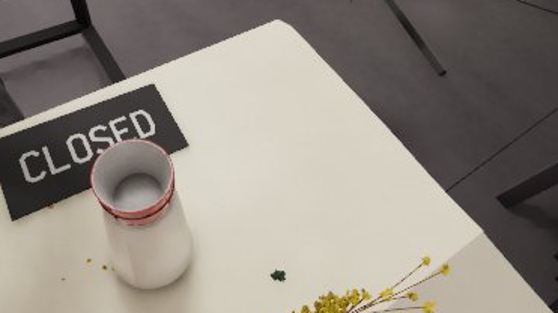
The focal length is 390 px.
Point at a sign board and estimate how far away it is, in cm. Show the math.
Location: (41, 155)
Opposite edges: (0, 181), (171, 113)
Span in pixels = √((171 - 0)² + (181 - 113)²) = 184 px
True span ≈ 20.3 cm
Depth = focal length · true span / span in pixels = 390 · 20.3 / 184 = 43.0 cm
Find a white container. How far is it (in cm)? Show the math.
Location: (124, 187)
Opposite edges: (96, 159), (168, 195)
Span in pixels = √((168 - 96)² + (195 - 159)²) = 80 px
True span ≈ 5.4 cm
Depth = focal length · true span / span in pixels = 390 · 5.4 / 80 = 26.3 cm
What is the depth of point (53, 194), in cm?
42.0
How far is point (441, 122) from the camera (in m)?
1.513
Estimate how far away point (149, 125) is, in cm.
47.5
